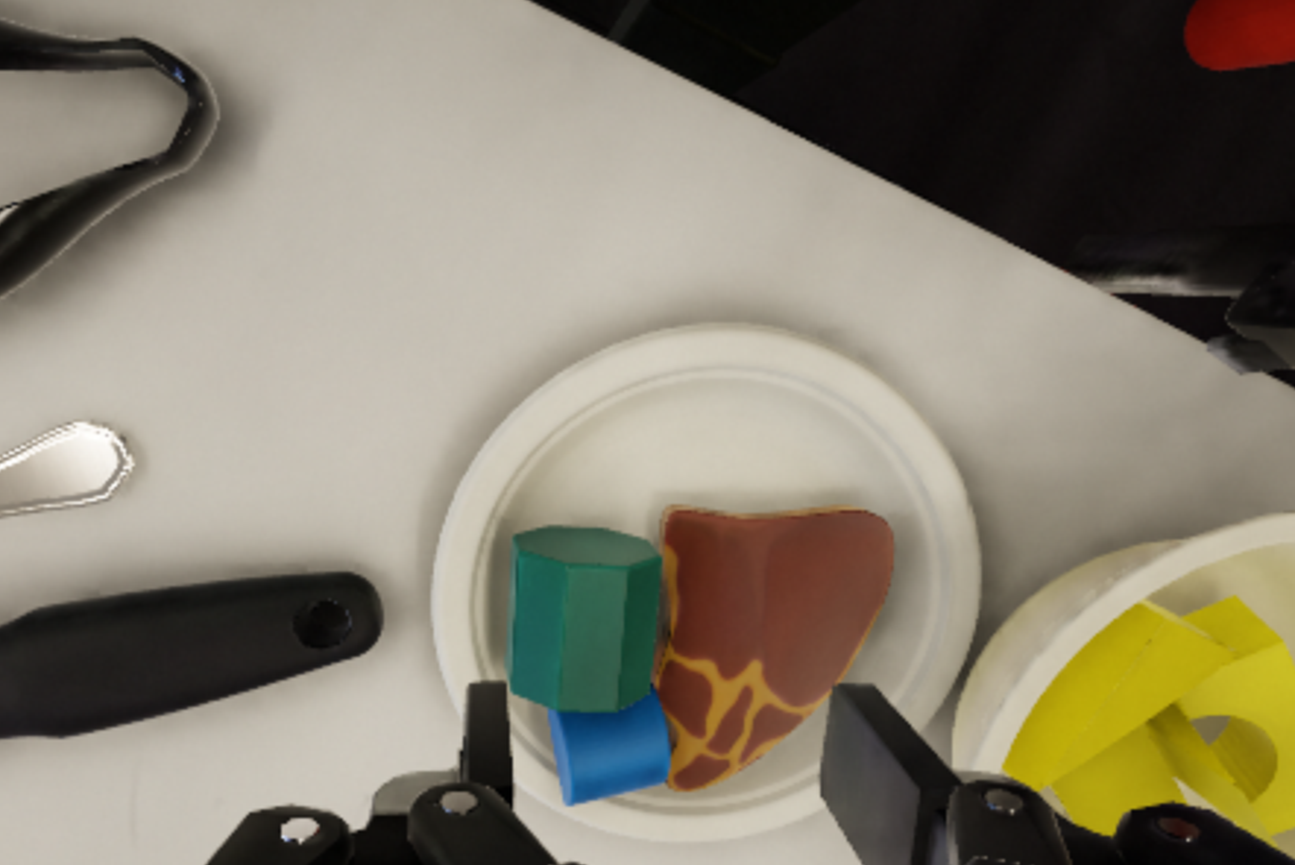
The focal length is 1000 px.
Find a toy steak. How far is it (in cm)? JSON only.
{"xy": [745, 664], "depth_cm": 28.1}
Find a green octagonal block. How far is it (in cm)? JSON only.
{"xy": [578, 579], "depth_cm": 24.5}
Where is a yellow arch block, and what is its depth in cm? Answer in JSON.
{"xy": [1293, 778], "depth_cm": 28.0}
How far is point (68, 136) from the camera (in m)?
0.243
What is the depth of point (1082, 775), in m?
0.288
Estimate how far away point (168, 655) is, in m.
0.262
